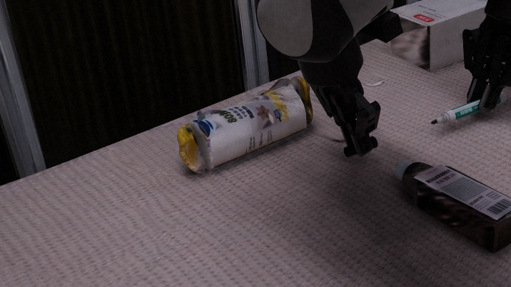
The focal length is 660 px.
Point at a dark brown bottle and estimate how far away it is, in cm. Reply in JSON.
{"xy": [465, 211], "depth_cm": 69.5}
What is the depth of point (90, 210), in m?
0.834
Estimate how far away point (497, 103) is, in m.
0.935
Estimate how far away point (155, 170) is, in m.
0.904
